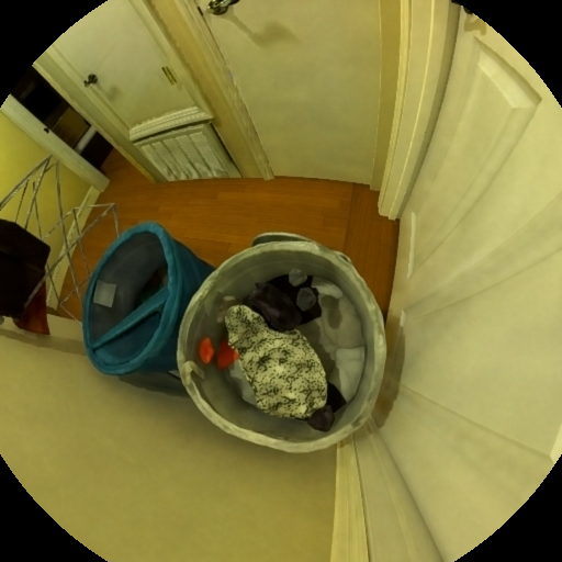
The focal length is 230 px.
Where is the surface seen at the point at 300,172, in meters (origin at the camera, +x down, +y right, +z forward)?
(-0.541, 0.096, 1.048)

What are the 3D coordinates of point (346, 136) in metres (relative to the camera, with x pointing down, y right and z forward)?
(-0.567, 0.257, 0.744)

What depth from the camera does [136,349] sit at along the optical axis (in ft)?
1.529

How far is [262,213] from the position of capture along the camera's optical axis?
3.551 feet

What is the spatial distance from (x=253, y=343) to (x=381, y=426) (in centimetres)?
38.3

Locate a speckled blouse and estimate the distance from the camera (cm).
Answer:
[303,390], 42.1 cm

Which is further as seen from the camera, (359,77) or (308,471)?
(359,77)

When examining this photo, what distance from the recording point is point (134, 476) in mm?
203

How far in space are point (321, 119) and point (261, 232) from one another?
1.880ft

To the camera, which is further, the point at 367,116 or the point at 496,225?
the point at 367,116

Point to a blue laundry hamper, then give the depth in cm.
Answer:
[113,323], 66.1 cm

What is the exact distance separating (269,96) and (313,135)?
0.804 feet

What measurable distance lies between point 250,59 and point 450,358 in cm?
93.4

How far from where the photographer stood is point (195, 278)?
0.581 meters

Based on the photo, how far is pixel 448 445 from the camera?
0.566 ft

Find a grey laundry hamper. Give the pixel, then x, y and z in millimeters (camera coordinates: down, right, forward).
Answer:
[283,256], at (-58, 6, 531)

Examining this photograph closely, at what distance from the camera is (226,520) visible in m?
0.184

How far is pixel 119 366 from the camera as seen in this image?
0.457 meters

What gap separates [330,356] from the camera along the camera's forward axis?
22.02 inches

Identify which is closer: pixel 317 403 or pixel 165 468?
pixel 165 468
